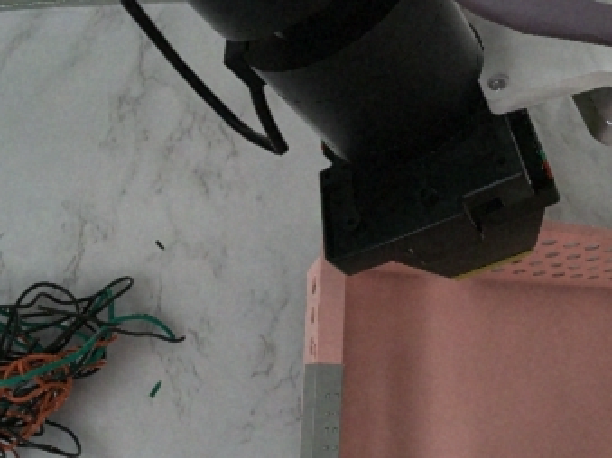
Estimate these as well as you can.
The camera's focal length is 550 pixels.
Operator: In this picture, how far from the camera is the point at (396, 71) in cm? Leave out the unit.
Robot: 12.6
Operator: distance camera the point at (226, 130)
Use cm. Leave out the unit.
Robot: 36.6
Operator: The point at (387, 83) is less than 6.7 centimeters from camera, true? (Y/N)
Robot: N
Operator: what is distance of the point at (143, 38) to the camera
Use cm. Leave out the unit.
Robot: 38.6
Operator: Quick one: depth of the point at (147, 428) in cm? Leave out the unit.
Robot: 28.7
